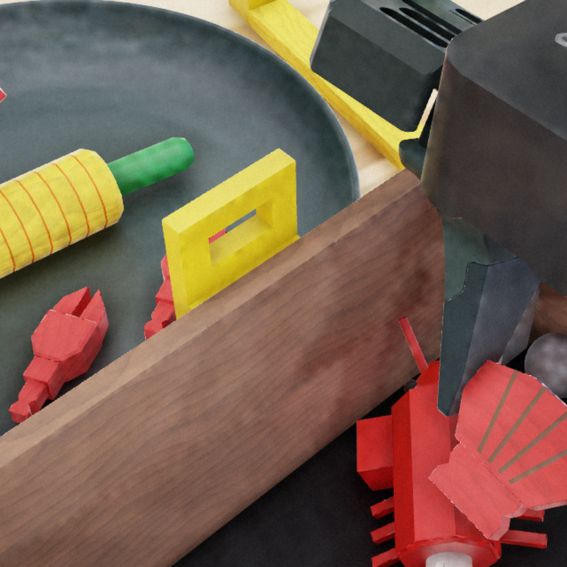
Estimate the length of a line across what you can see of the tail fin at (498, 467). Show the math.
True size ≈ 4.0 cm
Edges: (460, 510), (561, 399)
Apparent size = √((561 − 460)² + (510 − 399)²) = 150 px
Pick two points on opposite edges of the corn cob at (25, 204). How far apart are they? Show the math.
True size ≈ 3.2 cm
Edges: (13, 178), (49, 254)
Apparent size = √((49 − 13)² + (254 − 178)²) = 84 px
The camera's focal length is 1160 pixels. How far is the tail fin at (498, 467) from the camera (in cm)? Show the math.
Distance = focal length × true size ÷ apparent size = 1160 × 4.0 ÷ 150 = 30.9 cm
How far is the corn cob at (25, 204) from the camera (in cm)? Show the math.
Distance = focal length × true size ÷ apparent size = 1160 × 3.2 ÷ 84 = 44.2 cm
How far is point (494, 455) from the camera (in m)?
0.311
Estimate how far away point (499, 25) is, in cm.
21.5
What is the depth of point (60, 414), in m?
0.288
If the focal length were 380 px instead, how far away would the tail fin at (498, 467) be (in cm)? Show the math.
Distance = focal length × true size ÷ apparent size = 380 × 4.0 ÷ 150 = 10.1 cm
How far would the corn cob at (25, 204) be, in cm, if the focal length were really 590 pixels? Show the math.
Distance = focal length × true size ÷ apparent size = 590 × 3.2 ÷ 84 = 22.5 cm
